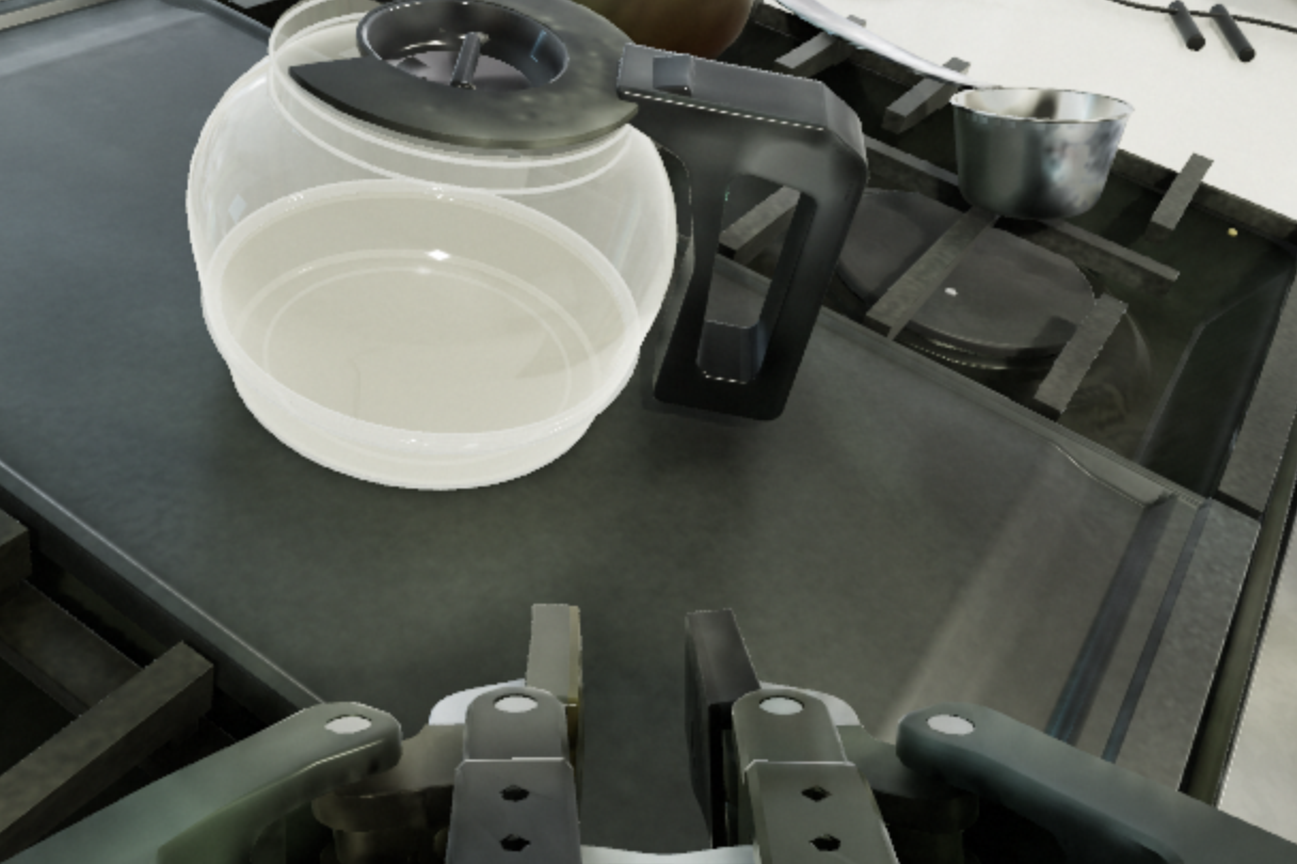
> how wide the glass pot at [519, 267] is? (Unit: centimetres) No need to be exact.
16
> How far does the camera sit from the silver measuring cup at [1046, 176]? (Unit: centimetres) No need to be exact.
45
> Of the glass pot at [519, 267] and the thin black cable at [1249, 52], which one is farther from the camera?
thin black cable
